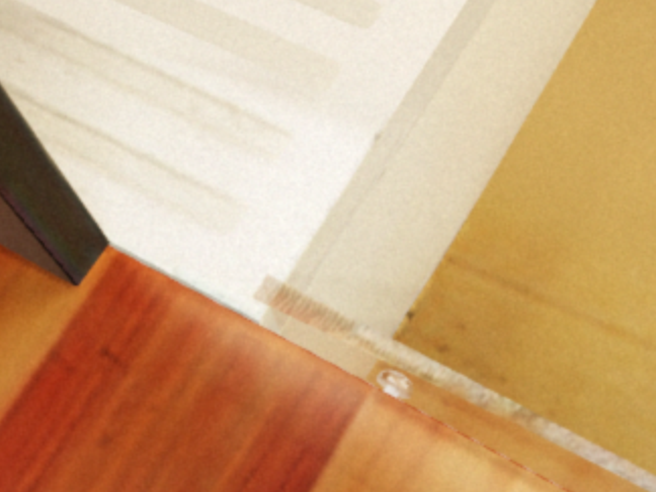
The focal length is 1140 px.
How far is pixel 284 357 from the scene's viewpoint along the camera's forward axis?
213mm

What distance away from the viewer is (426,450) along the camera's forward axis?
20.3 cm

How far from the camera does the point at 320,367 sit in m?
0.212

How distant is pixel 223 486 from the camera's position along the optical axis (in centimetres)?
20.3

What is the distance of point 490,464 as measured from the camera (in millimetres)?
201

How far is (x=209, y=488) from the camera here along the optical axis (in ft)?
0.668

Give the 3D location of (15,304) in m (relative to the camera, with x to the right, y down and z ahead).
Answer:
(-0.063, 0.012, 0.224)

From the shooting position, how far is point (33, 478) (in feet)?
0.681

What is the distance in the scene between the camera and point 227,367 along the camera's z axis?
21.4cm

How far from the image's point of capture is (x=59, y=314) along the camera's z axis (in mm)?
222
